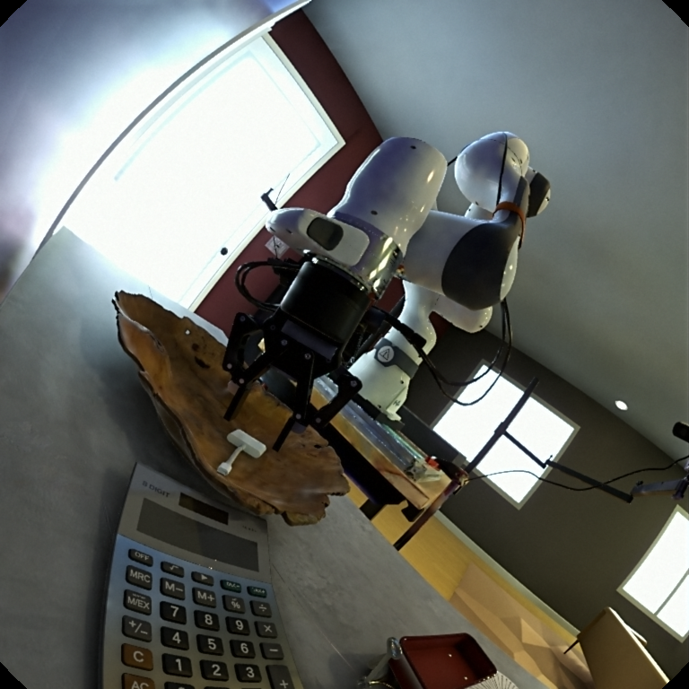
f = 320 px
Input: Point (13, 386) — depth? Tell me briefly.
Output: Point (13, 386) sits 12.7 cm from the camera.
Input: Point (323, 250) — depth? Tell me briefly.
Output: Point (323, 250) sits 25.3 cm from the camera.
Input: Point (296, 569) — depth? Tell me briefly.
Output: Point (296, 569) sits 20.6 cm from the camera.
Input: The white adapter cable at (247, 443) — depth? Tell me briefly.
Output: The white adapter cable at (247, 443) sits 29.6 cm from the camera.
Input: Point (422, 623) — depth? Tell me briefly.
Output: Point (422, 623) sits 22.2 cm from the camera.
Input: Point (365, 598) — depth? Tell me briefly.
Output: Point (365, 598) sits 21.8 cm from the camera.
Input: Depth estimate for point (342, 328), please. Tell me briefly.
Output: The distance between the lens and point (342, 328) is 28.4 cm.
